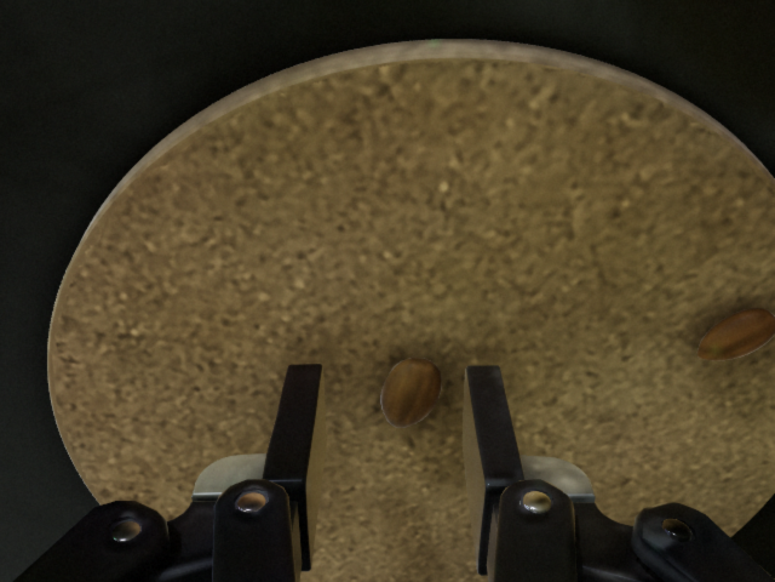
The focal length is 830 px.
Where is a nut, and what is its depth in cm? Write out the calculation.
Pixel: (400, 403)
Opposite edges: (385, 379), (435, 404)
Span in the image = sqrt((435 - 385)**2 + (404 - 379)**2) = 56 px
True span ~ 1.3 cm
Depth = focal length * true span / span in the image = 830 * 1.3 / 56 = 19.3 cm
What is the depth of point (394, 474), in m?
0.209
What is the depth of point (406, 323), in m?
0.180
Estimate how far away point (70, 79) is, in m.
0.157
